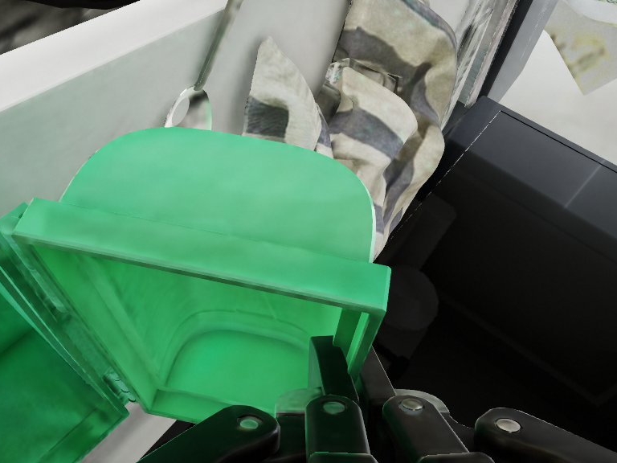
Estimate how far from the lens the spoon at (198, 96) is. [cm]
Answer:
26.9 cm.
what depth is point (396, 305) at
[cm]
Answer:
48.9 cm.
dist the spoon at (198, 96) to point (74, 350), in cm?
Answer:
14.5 cm.
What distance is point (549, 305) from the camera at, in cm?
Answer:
52.8 cm.
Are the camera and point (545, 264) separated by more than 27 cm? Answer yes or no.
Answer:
Yes.
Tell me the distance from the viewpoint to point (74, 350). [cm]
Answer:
16.3 cm.
